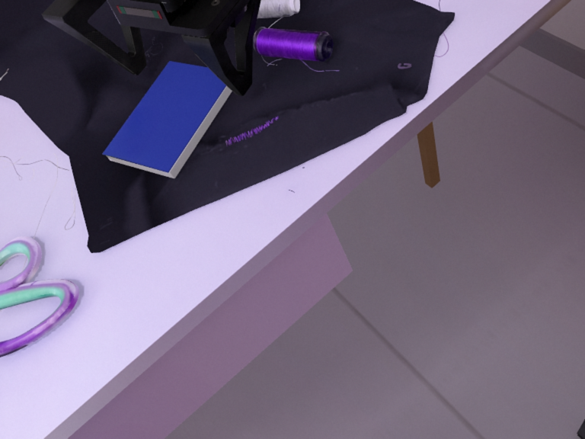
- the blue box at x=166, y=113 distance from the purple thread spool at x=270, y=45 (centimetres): 9
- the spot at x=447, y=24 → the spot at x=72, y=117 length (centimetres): 30
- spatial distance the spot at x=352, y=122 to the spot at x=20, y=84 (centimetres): 31
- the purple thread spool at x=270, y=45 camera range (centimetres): 43
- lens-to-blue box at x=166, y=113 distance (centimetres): 43
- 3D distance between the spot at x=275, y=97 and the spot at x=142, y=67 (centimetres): 11
